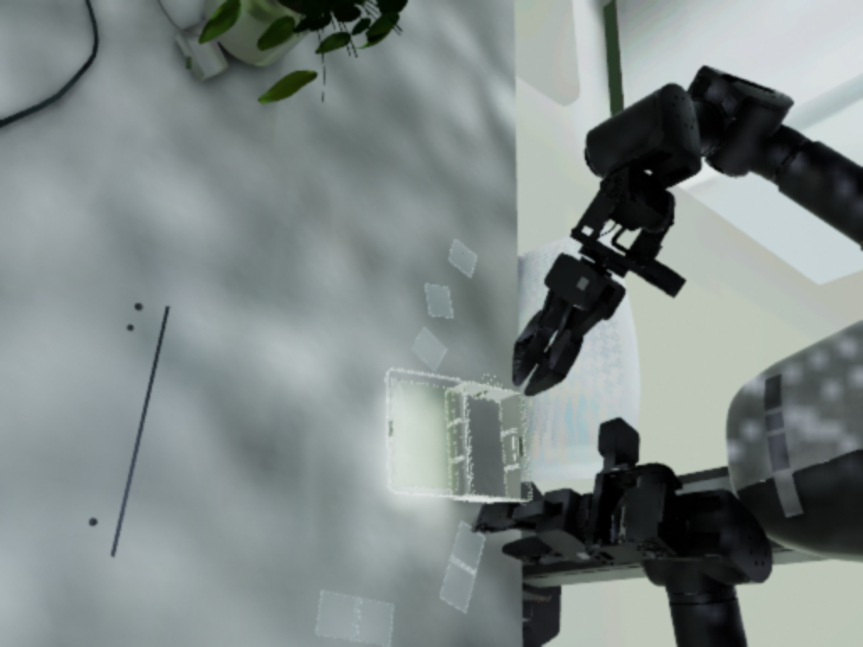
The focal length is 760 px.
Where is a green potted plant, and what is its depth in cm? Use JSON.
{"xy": [246, 36], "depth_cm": 99.8}
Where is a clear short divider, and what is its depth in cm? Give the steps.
Pixel: (434, 300)
Edge pixels: (436, 284), (441, 316)
Size in the image = sqrt((441 - 436)^2 + (316 - 284)^2) = 32 px
True size: about 5.1 cm
Depth = focal length * true size / size in the image = 760 * 5.1 / 32 = 121.1 cm
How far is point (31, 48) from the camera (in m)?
0.848
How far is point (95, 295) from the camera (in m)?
0.806
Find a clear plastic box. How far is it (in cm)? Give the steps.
Pixel: (484, 442)
Edge pixels: (459, 379), (459, 500)
Size in the image = 500 - 379 = 121 px
True size: about 17.0 cm
Depth = focal length * true size / size in the image = 760 * 17.0 / 121 = 106.8 cm
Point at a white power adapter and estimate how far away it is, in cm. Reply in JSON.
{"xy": [203, 58], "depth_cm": 98.2}
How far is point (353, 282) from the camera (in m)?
1.048
